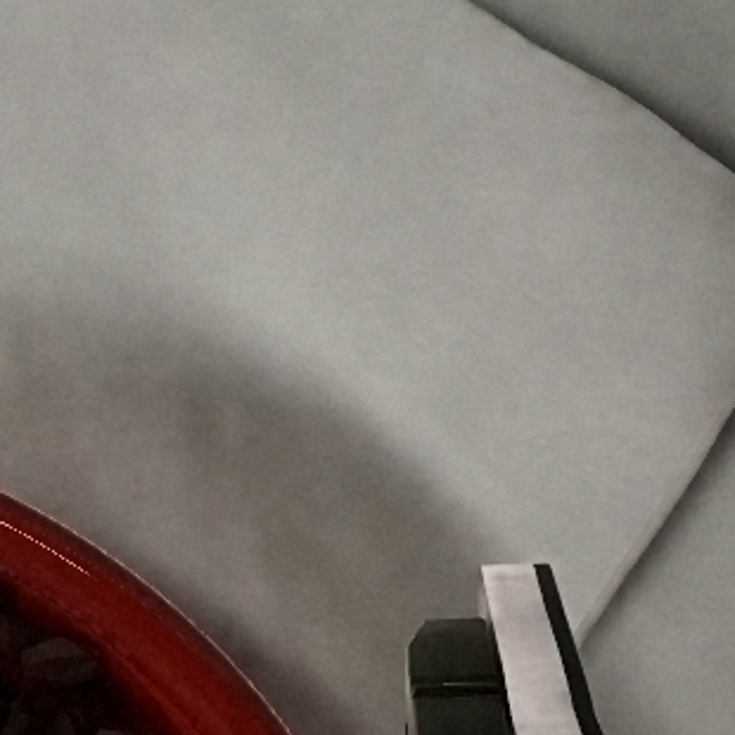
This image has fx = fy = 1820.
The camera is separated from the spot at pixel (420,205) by 24 cm.
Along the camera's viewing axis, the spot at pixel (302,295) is 24 cm out.
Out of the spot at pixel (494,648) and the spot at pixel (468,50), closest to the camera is the spot at pixel (494,648).
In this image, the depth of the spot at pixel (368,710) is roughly 25 cm.
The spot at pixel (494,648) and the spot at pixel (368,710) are 10 cm apart.
